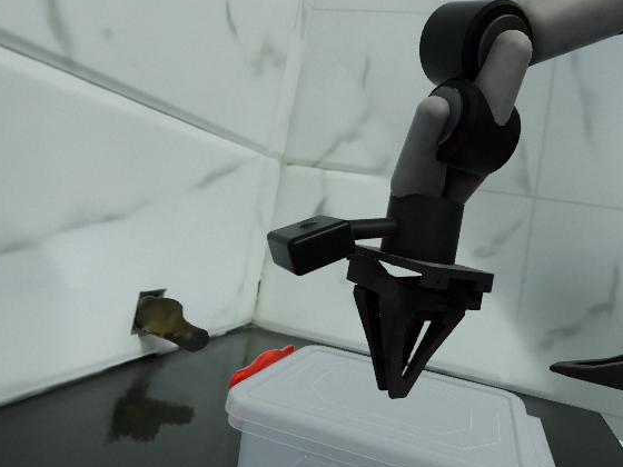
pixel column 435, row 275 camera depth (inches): 10
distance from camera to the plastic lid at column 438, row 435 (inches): 10
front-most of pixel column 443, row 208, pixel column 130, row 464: pixel column 443, row 208
